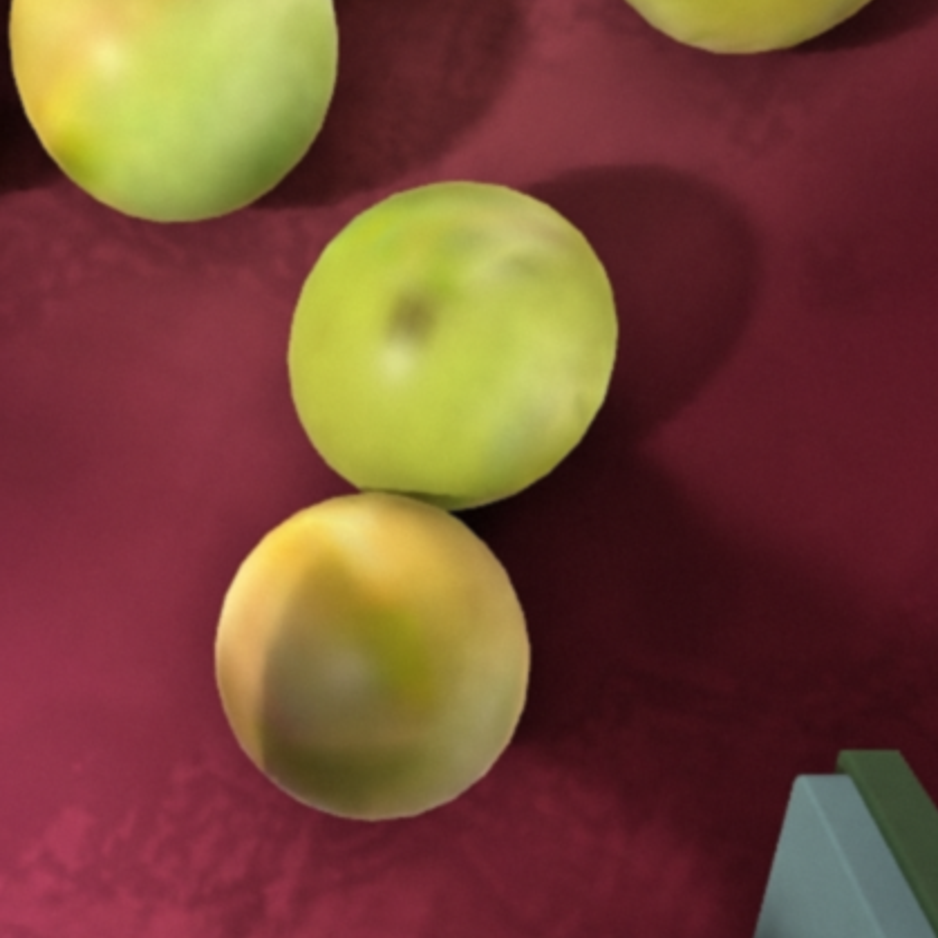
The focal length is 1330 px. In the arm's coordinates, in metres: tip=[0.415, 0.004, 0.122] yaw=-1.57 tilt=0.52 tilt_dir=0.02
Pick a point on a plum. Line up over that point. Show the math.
Plum: at (343, 634)
Where the gripper would land: (324, 785)
Offset right in the picture ≈ 0.001 m
Offset up in the picture ≈ 0.014 m
Picture right, in the arm's axes = (cos(yaw), sin(yaw)) = (cos(-1.57), sin(-1.57)) = (0.001, -1.000)
Picture up, in the arm's axes = (-sin(yaw), cos(yaw)) = (1.000, 0.001)
Move = offset right × picture right + offset up × picture up = 0.001 × (0.001, -1.000) + 0.014 × (1.000, 0.001) = (0.014, -0.001) m
New position = tip + move = (0.415, 0.004) + (0.014, -0.001) = (0.429, 0.003) m
Distance to move = √(0.014² + (-0.001)²) = 0.014 m
Lined up before moving (within 0.02 m)? 0.014 < 0.02, so yes
